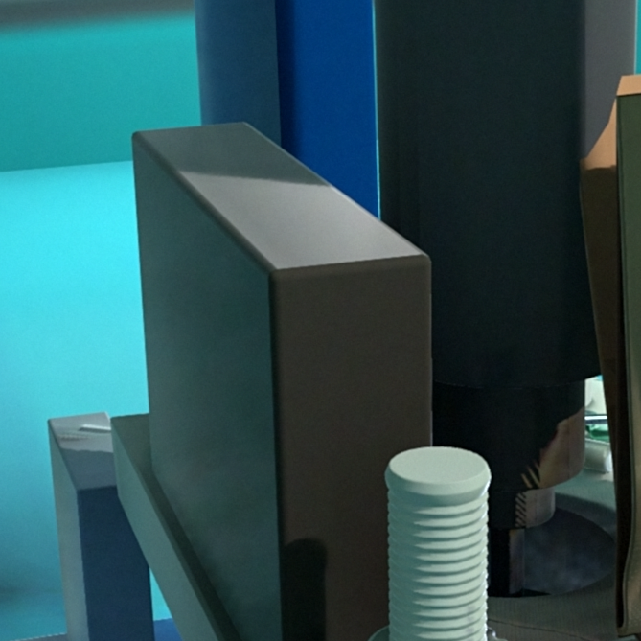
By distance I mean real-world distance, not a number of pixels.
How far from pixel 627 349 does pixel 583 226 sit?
6.0cm

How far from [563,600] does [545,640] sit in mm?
40

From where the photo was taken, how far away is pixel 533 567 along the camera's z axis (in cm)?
86.3

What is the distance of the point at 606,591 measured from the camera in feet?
2.477

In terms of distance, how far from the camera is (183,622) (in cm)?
80.2

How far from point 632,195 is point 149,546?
34.6 centimetres

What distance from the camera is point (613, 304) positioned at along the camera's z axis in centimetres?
70.5

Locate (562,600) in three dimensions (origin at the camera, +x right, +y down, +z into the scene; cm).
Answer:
(10.7, 12.3, 74.7)

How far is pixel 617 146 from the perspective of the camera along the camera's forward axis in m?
0.663

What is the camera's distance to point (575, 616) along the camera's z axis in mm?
732

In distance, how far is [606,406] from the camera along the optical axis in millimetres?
707

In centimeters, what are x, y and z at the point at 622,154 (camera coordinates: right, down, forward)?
(11.5, -6.3, 65.8)

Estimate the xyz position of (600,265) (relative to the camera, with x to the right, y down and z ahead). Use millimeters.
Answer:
(115, -22, 703)

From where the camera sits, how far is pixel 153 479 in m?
0.882

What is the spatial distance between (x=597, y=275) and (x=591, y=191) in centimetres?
3.4

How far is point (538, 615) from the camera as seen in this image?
733mm
